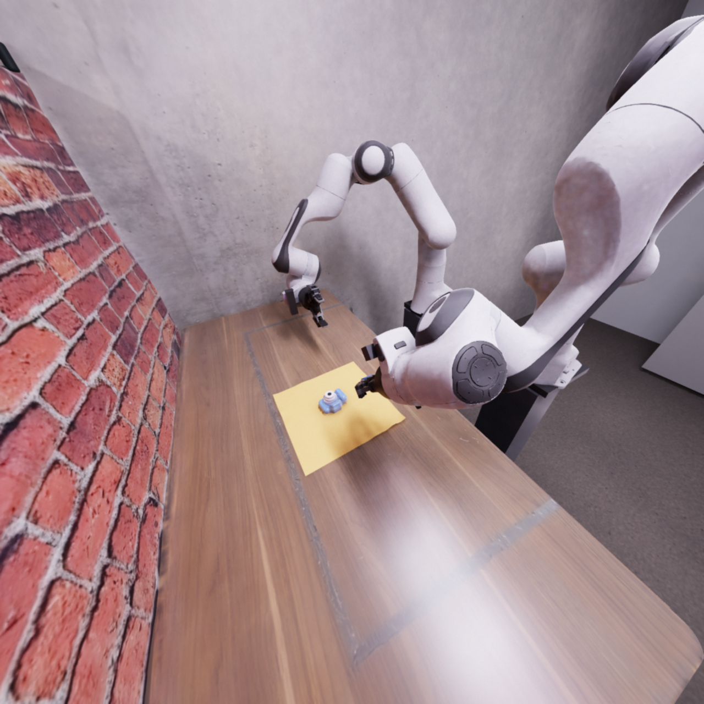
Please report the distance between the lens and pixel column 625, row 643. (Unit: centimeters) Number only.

36.8

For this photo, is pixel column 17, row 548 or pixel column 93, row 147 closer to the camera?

pixel column 17, row 548

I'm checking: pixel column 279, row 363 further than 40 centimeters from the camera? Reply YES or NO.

YES

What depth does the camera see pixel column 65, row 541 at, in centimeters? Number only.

33.4

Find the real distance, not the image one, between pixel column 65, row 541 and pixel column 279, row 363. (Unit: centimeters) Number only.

64.7

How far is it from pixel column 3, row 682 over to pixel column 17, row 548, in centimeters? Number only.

11.3

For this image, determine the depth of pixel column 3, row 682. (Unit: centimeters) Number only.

23.9

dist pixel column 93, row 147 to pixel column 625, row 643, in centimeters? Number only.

171.2

